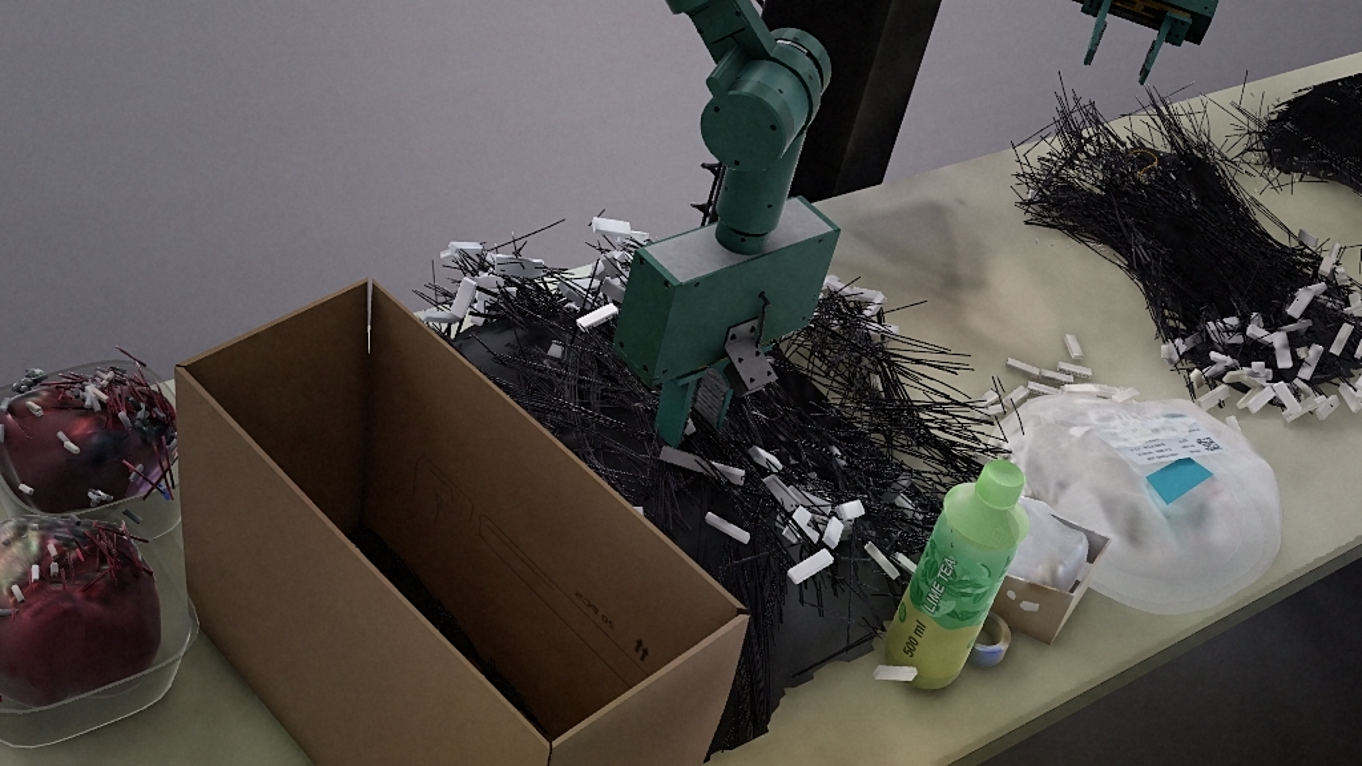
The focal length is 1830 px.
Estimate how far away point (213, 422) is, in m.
1.144
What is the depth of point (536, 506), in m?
1.206
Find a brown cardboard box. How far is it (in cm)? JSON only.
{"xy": [597, 666], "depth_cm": 122.5}
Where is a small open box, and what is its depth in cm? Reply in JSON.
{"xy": [1060, 608], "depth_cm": 145.5}
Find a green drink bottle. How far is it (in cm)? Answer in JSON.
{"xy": [960, 580], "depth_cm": 133.0}
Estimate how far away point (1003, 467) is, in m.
1.303
